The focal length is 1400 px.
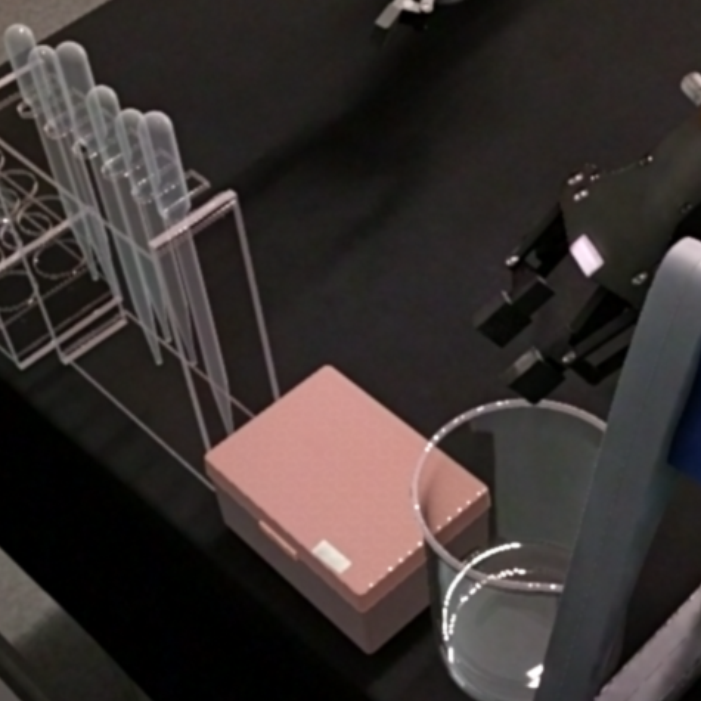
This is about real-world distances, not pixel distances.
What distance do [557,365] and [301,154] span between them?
1.308ft

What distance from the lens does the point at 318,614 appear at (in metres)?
0.678

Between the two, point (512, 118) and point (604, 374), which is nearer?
point (604, 374)

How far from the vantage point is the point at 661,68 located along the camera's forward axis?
3.065 feet

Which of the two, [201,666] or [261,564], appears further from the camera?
[201,666]

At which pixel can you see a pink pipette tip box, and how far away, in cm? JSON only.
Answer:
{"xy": [353, 495], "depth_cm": 65.7}

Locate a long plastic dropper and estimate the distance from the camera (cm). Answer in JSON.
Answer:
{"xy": [157, 161], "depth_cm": 58.1}

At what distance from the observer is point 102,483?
2.546 feet

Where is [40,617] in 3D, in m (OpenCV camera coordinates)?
(-0.349, 0.301, 1.568)

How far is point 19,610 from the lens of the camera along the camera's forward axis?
1.577 metres

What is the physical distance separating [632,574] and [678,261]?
126 mm

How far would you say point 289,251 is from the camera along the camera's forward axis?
85.1cm

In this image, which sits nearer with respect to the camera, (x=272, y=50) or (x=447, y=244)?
(x=447, y=244)

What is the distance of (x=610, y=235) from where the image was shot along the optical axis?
0.548 metres

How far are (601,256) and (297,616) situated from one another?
24.6 centimetres

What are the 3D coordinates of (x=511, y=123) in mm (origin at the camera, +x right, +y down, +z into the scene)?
(104, -148, 912)

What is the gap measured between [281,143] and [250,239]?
91mm

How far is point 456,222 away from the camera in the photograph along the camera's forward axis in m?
0.854

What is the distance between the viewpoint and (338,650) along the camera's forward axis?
2.179 ft
